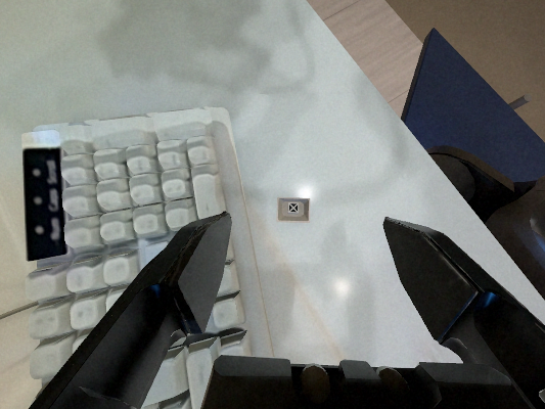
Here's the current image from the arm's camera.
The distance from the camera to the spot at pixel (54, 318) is 4.6 inches.
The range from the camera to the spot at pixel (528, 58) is 38.7 inches.
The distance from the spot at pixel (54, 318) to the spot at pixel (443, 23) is 72.7 inches.
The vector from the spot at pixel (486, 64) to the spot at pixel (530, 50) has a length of 11.6 inches.
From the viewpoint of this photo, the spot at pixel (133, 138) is 5.2 inches away.
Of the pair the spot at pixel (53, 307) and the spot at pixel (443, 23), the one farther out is the spot at pixel (443, 23).
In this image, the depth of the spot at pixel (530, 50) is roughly 38.9 inches.
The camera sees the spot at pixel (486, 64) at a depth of 39.0 inches.
